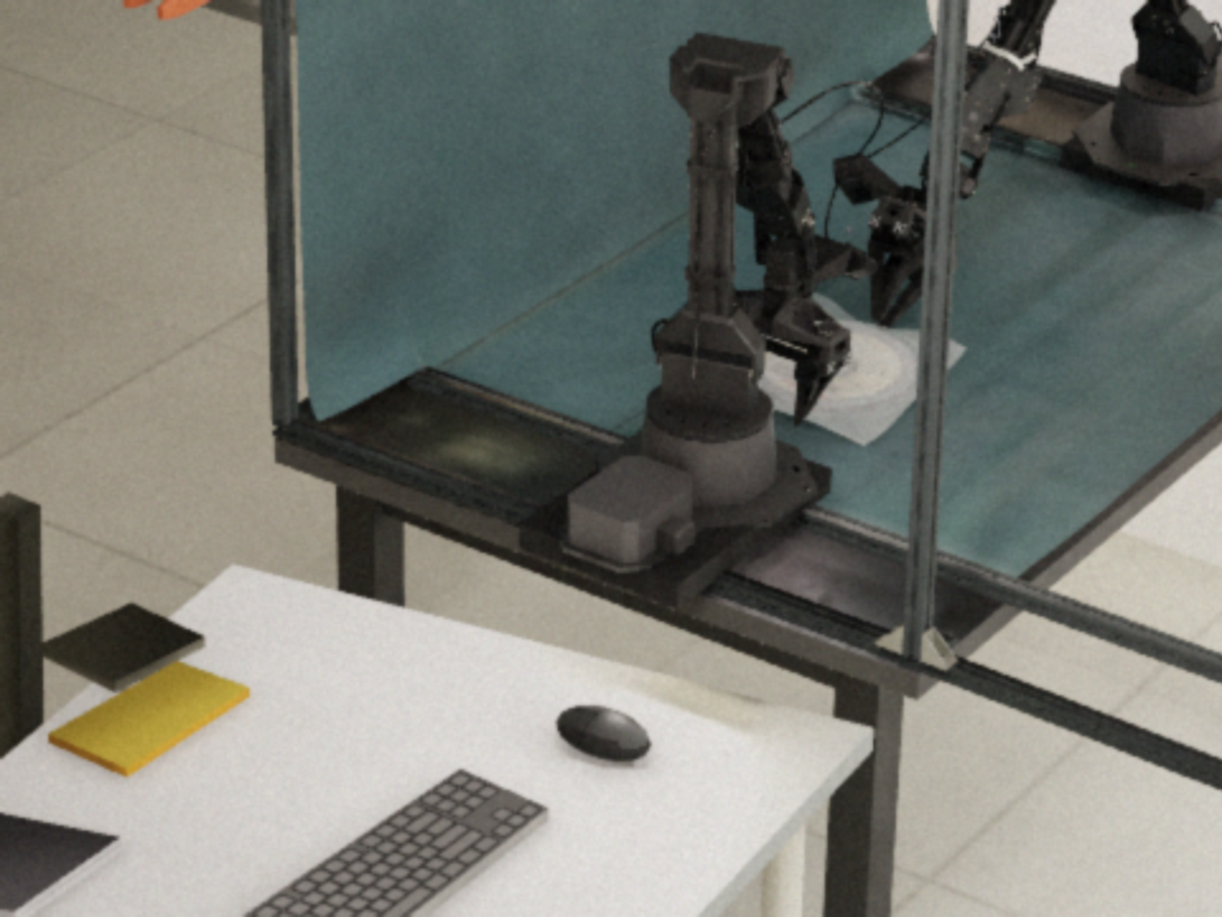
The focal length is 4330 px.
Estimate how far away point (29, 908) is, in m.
3.663
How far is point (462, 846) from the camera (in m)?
3.754
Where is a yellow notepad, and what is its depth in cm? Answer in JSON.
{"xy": [197, 694], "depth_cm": 395.4}
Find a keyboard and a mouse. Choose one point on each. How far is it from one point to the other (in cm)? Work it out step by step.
Keyboard: at (451, 816), depth ~ 379.4 cm
Mouse: at (602, 727), depth ~ 388.5 cm
Gap in the image plane ~ 14.6 cm
Depth gap = 388.5 - 379.4 = 9.1 cm
Straight-line distance = sqrt(gap in the image plane**2 + depth gap**2) = sqrt(14.6**2 + 9.1**2) = 17.2 cm
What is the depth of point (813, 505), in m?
4.236
